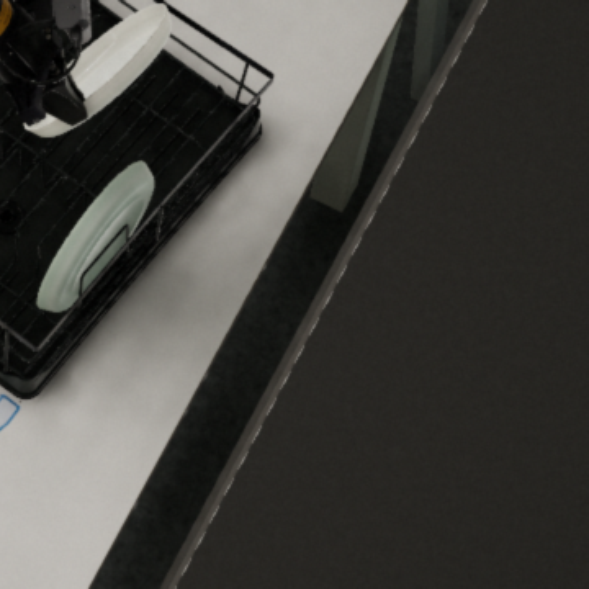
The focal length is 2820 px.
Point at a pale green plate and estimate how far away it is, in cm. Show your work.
Pixel: (98, 229)
Opposite edges: (38, 307), (150, 173)
Span in pixels = sqrt((150 - 38)^2 + (307 - 173)^2) = 175 px
Real span: about 17.7 cm
Distance from the camera = focal length * real span / span in pixels = 2820 * 17.7 / 175 = 285.2 cm
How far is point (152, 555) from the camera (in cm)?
364.6
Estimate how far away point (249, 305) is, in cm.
379.2
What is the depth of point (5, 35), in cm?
261.3
